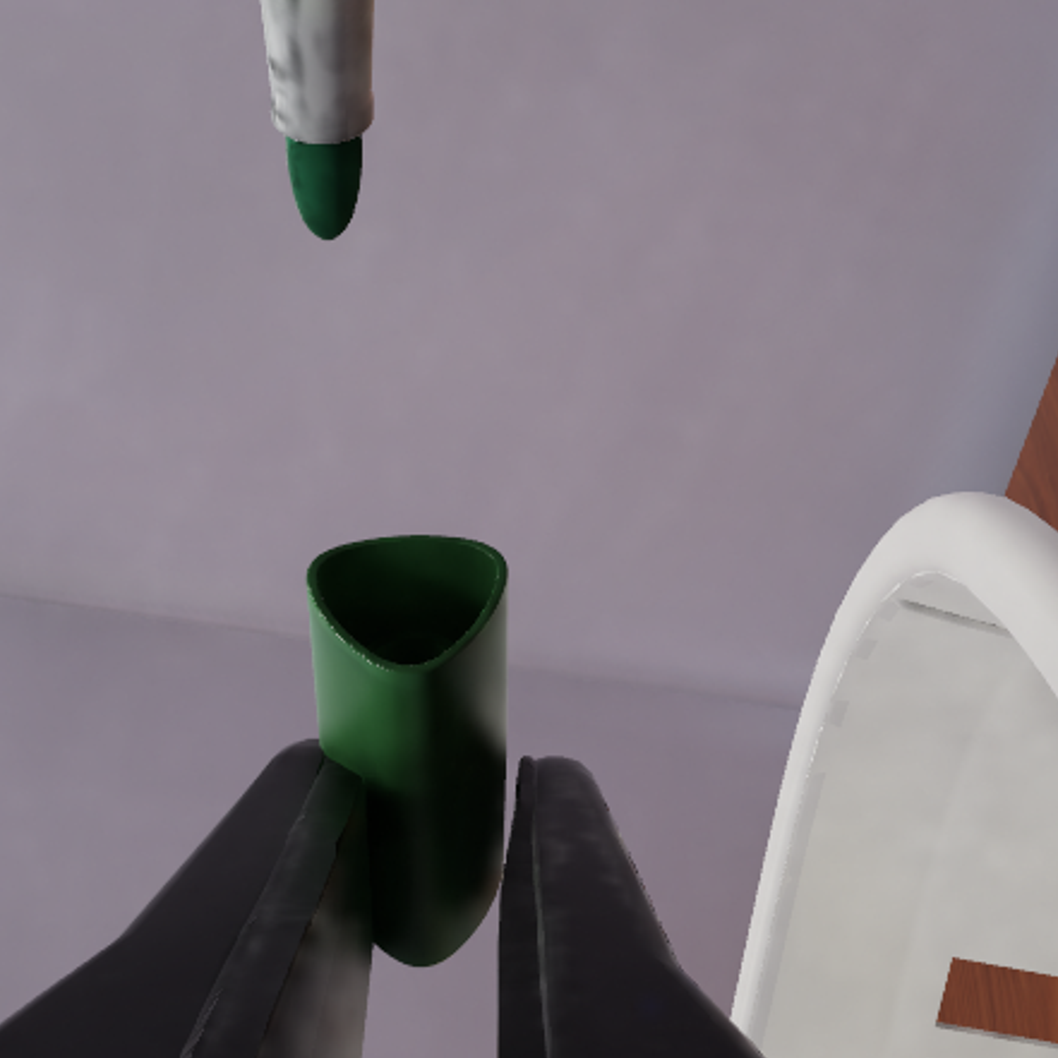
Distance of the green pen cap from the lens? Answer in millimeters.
140 millimetres
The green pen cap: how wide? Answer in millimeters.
12 millimetres
